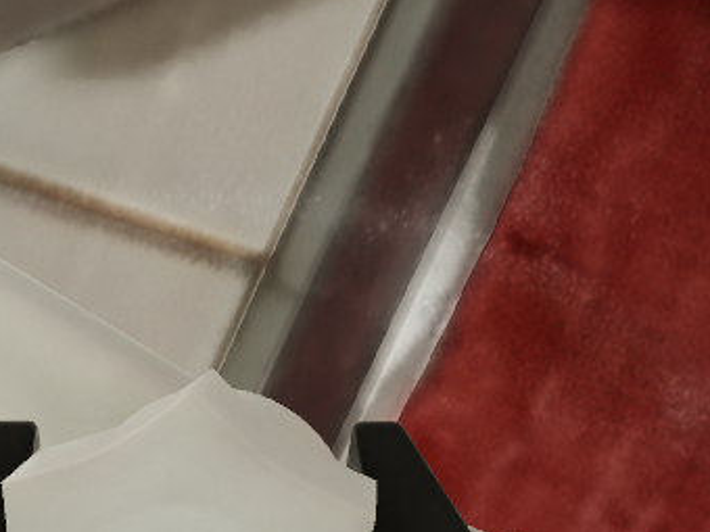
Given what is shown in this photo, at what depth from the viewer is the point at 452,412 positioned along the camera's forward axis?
368 millimetres

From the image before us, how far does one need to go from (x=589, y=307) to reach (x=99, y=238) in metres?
0.136

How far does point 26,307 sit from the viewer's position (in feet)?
0.509

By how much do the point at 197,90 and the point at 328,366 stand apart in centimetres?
9.3

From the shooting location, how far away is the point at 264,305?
1.155 ft

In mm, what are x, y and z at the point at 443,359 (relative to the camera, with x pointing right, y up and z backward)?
(23, -25, -367)

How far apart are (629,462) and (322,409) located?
0.079 metres

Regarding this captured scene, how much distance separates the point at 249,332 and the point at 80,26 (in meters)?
0.112

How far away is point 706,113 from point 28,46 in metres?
0.182

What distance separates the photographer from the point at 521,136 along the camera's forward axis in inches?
14.51

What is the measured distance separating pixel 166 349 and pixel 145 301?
1.9 centimetres

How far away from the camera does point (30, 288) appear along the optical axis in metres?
0.159

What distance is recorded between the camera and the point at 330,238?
348 millimetres

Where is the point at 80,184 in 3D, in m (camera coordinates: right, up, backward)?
(-0.058, 0.017, -0.283)

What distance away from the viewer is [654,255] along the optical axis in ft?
1.175

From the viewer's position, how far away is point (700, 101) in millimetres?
359

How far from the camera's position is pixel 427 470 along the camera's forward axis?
0.376 feet

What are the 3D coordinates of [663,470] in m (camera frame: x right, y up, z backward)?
(0.075, -0.050, -0.348)
